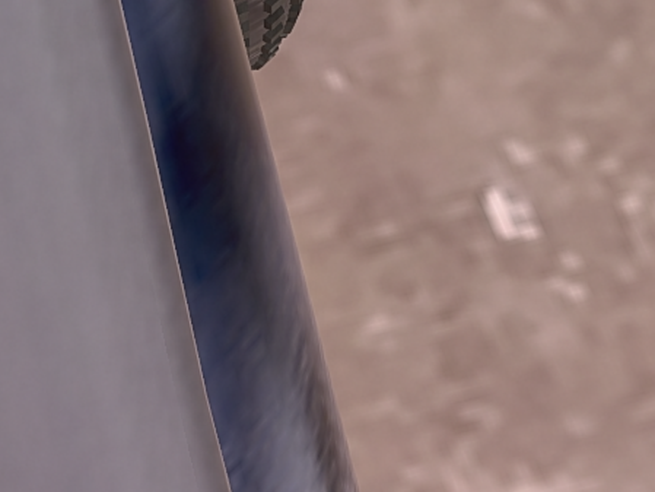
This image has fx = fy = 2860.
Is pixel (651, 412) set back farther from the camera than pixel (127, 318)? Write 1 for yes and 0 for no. 1
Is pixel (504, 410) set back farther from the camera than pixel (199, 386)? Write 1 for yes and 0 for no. 1
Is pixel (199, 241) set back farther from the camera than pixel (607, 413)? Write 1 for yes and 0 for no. 0
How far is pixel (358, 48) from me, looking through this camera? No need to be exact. Looks like 0.94 m.
